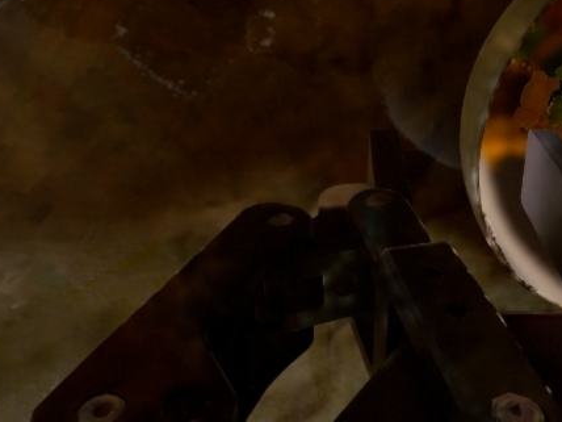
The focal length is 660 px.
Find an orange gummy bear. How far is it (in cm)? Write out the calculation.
Pixel: (539, 87)
Endpoints: (523, 127), (547, 75)
Size in pixels = √((547 − 523)² + (127 − 75)²) = 57 px
Actual size ≈ 2.0 cm
Depth = focal length × actual size ÷ size in pixels = 660 × 2.0 ÷ 57 = 23.2 cm
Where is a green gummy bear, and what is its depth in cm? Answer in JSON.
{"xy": [554, 116], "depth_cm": 23.3}
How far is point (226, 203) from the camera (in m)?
0.227
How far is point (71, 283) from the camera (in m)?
0.225
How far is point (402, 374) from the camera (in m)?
0.087
